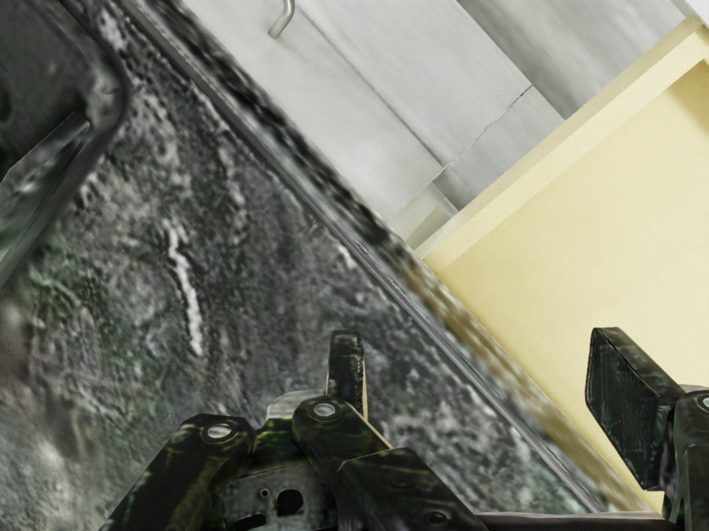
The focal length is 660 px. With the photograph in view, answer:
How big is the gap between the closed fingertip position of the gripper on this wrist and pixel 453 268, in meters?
0.33

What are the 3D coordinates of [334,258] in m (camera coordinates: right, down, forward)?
(-0.011, -0.004, 0.355)

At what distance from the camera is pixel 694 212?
0.43 m

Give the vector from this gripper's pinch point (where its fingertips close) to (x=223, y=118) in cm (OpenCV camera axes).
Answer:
(-9.9, -10.1, 17.7)

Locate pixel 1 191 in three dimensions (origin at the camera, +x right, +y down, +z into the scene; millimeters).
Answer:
(-193, -41, 364)

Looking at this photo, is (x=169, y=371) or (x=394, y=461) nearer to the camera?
(x=394, y=461)

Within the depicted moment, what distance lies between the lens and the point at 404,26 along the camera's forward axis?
70.8 centimetres

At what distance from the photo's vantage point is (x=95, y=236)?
41.1 centimetres

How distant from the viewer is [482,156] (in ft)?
2.02

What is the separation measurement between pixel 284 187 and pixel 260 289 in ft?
0.21

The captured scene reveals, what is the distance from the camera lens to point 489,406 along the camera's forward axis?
35.4cm

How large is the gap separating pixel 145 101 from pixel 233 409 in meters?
0.19

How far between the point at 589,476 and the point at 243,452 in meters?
0.30

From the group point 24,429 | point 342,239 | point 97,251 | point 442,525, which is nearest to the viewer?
point 442,525

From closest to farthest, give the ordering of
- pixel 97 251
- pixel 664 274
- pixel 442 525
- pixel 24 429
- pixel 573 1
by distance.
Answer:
pixel 442 525
pixel 97 251
pixel 664 274
pixel 24 429
pixel 573 1

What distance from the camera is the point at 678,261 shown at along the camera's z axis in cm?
44.3

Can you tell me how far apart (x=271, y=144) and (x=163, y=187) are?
74 mm

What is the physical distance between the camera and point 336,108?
1.513ft

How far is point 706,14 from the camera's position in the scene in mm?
304

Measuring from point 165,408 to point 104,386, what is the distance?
49 mm

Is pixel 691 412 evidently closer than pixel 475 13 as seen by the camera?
Yes

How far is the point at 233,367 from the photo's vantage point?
409mm

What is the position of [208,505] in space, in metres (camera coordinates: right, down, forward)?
(-0.023, 0.037, 0.103)

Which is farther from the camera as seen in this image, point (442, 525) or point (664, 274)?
point (664, 274)

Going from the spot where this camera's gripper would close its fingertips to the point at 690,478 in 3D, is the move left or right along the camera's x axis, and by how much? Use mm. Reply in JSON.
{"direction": "right", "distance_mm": 19}

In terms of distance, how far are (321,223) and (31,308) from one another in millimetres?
235

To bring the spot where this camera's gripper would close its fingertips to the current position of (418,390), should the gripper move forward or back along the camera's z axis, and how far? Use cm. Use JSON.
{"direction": "forward", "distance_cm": 19.4}
